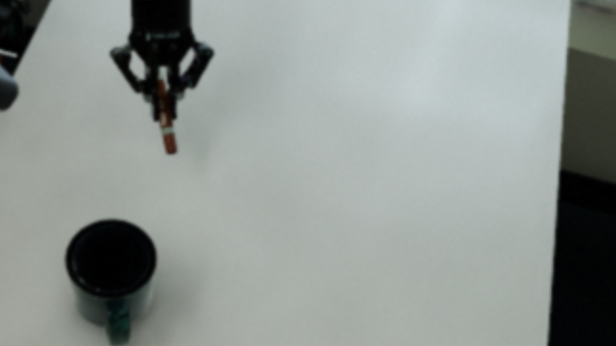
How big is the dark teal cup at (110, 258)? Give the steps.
Physical size: about 13.4 cm
Opposite edges: (100, 326), (117, 218)
Size in pixels = sqrt((117 - 100)^2 + (326 - 218)^2) = 109 px
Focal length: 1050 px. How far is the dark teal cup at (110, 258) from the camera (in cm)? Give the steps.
Depth = focal length * physical size / size in pixels = 1050 * 13.4 / 109 = 129.1 cm
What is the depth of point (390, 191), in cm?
145.1
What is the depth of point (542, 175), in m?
1.504
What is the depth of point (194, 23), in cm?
156.3
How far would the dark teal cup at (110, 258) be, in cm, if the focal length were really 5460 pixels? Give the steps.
Depth = focal length * physical size / size in pixels = 5460 * 13.4 / 109 = 671.2 cm
